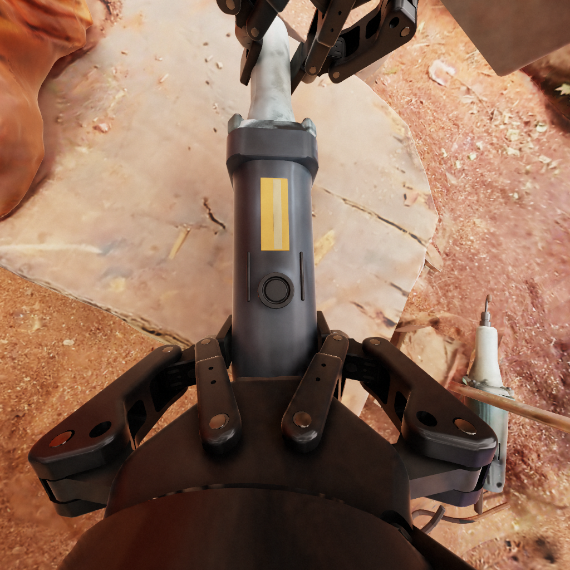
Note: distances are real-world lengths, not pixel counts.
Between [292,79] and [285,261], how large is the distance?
0.165 metres

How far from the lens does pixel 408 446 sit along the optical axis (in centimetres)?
6.8

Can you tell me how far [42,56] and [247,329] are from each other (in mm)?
332

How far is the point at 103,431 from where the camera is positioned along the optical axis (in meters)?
0.070

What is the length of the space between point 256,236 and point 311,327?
0.064 metres

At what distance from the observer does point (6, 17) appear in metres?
0.161

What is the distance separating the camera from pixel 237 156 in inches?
5.09

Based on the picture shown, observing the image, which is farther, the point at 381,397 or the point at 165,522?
the point at 381,397

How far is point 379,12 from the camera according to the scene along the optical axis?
139 millimetres

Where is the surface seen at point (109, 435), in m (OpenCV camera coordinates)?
(-0.055, 0.047, 0.065)

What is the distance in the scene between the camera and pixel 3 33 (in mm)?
161

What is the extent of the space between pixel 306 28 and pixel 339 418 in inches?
24.76

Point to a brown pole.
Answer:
[539,413]

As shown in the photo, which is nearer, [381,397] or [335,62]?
[381,397]

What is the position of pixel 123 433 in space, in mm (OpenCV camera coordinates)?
(-53, 49, 69)

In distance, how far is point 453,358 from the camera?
0.439m

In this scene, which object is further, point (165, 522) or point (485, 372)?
point (485, 372)

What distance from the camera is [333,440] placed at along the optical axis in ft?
0.209
